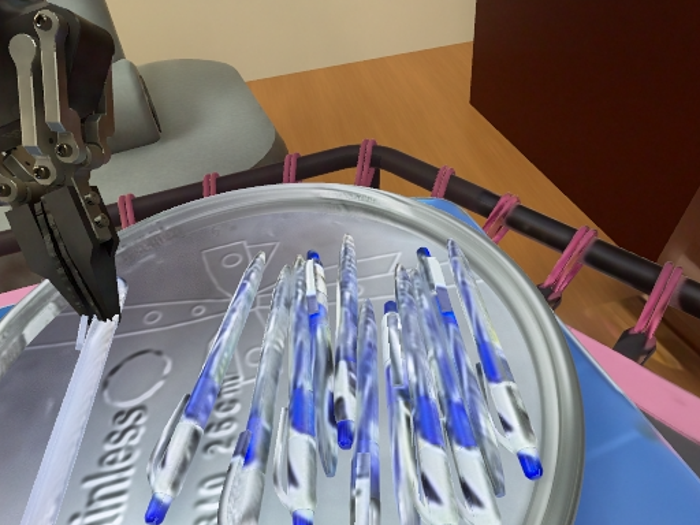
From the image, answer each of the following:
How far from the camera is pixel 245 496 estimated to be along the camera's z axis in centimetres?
17.2

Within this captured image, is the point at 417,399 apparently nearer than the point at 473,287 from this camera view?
Yes

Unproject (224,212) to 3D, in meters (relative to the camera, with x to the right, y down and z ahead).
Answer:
(-0.074, -0.030, 0.307)

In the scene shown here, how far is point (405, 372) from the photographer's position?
0.204 meters

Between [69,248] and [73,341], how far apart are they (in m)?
0.061

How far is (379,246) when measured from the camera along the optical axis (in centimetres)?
27.8

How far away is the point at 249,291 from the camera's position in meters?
0.248

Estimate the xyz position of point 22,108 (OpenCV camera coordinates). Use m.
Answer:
(-0.123, -0.058, 0.196)

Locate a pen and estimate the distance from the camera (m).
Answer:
[346, 369], 0.206 m

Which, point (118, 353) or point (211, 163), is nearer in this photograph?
point (118, 353)

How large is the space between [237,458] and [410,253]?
0.137m

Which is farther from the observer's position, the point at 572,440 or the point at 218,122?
the point at 218,122

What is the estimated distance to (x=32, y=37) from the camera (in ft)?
0.631

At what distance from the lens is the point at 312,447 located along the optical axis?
0.184 m

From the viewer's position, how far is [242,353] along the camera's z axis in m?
0.233

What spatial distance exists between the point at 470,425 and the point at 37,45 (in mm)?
212

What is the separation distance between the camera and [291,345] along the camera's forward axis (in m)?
0.220

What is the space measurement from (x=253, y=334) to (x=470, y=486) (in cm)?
11.9
